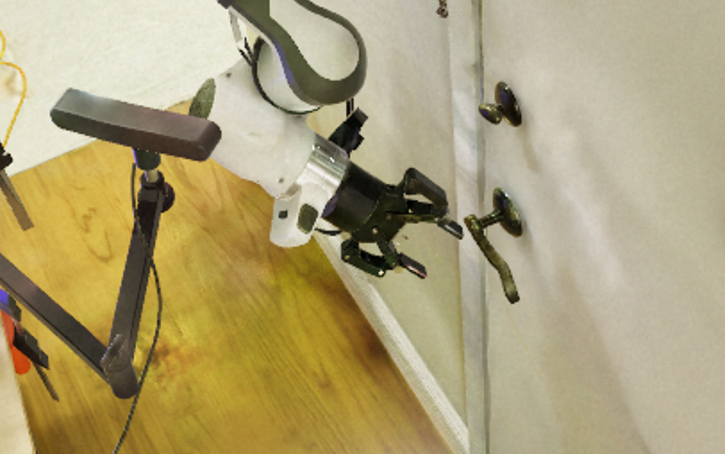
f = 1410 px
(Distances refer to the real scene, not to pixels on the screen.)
The segment joining the point at (218,190) and the point at (491,335) has a length of 1.09 m.
The z-distance from the camera to the point at (674,167) is 1.29 m.
The camera's distance to the point at (218,190) comes out to 3.01 m.
The vector from the point at (674,167) to the point at (409,326) has a length of 1.28 m.
